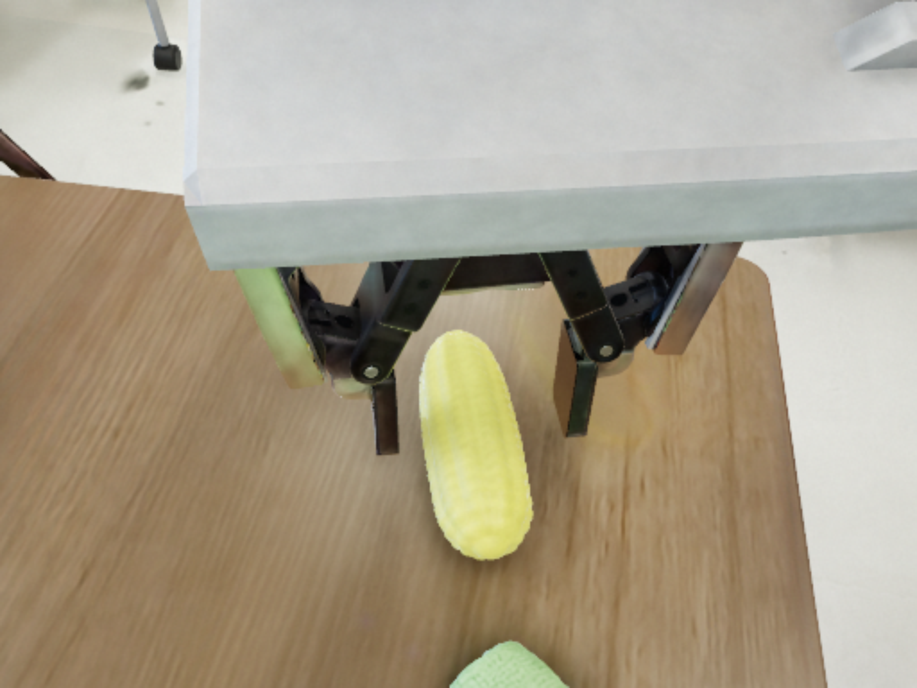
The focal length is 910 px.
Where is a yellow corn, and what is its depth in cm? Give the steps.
Pixel: (489, 450)
Endpoints: (424, 453), (520, 437)
Size in pixels = √((520 - 424)² + (453 - 437)²) = 97 px
Actual size ≈ 3.3 cm
Depth = focal length · actual size / size in pixels = 910 · 3.3 / 97 = 31.0 cm
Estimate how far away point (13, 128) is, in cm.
177.0
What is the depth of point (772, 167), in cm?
12.4
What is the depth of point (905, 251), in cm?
155.7
